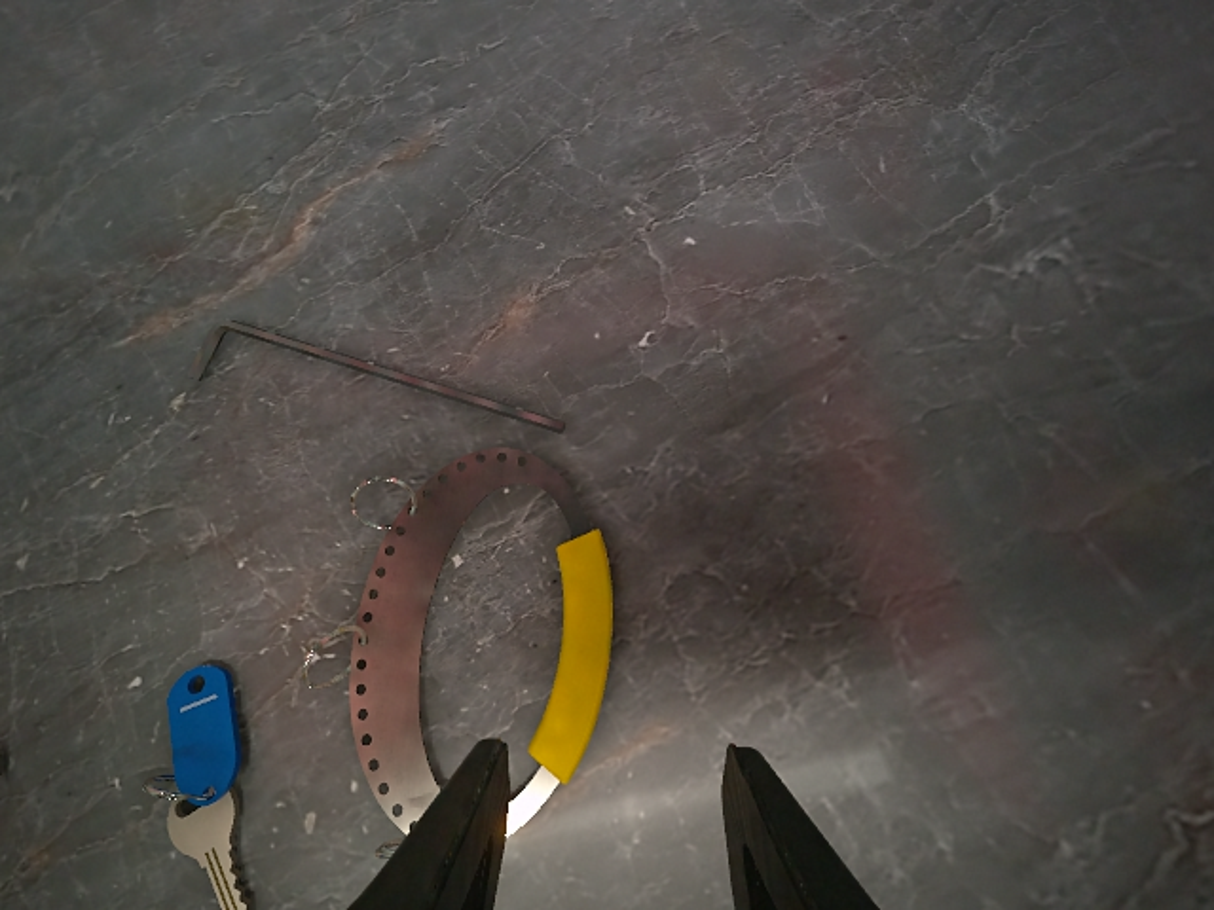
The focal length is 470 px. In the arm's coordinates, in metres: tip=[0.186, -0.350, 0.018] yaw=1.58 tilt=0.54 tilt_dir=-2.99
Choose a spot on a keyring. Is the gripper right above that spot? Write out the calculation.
Keyring: pixel (581, 613)
Spot straight below the gripper: (631, 673)
Gap right in the image ≈ -0.017 m
Gap up in the image ≈ 0.021 m
Image right, in the arm's axes = (cos(yaw), sin(yaw)) = (cos(1.58), sin(1.58)) = (-0.009, 1.000)
Image up, in the arm's axes = (-sin(yaw), cos(yaw)) = (-1.000, -0.009)
Move = gap right × image right + gap up × image up = -0.017 × (-0.009, 1.000) + 0.021 × (-1.000, -0.009) = (-0.021, -0.017) m
New position = tip + move = (0.186, -0.350) + (-0.021, -0.017) = (0.165, -0.367) m
Length of the move = √((-0.021)² + (-0.017)²) = 0.027 m
Lined up (within 0.02 m)? 0.027 ≥ 0.02, so no
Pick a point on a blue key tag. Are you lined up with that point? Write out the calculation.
Blue key tag: pixel (217, 725)
Spot straight below the gripper: (631, 673)
Gap right in the image ≈ -0.149 m
Gap up in the image ≈ -0.022 m
Image right, in the arm's axes = (cos(yaw), sin(yaw)) = (cos(1.58), sin(1.58)) = (-0.009, 1.000)
Image up, in the arm's axes = (-sin(yaw), cos(yaw)) = (-1.000, -0.009)
Move = gap right × image right + gap up × image up = -0.149 × (-0.009, 1.000) + (-0.022) × (-1.000, -0.009) = (0.023, -0.149) m
New position = tip + move = (0.186, -0.350) + (0.023, -0.149) = (0.209, -0.499) m
Length of the move = √(0.023² + (-0.149)²) = 0.151 m
Lined up (within 0.02 m)? 0.151 ≥ 0.02, so no
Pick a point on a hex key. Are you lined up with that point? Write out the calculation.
Hex key: pixel (418, 382)
Spot straight below the gripper: (631, 673)
Gap right in the image ≈ -0.086 m
Gap up in the image ≈ 0.108 m
Image right, in the arm's axes = (cos(yaw), sin(yaw)) = (cos(1.58), sin(1.58)) = (-0.009, 1.000)
Image up, in the arm's axes = (-sin(yaw), cos(yaw)) = (-1.000, -0.009)
Move = gap right × image right + gap up × image up = -0.086 × (-0.009, 1.000) + 0.108 × (-1.000, -0.009) = (-0.107, -0.087) m
New position = tip + move = (0.186, -0.350) + (-0.107, -0.087) = (0.079, -0.437) m
Length of the move = √((-0.107)² + (-0.087)²) = 0.138 m
Lined up (within 0.02 m)? 0.138 ≥ 0.02, so no
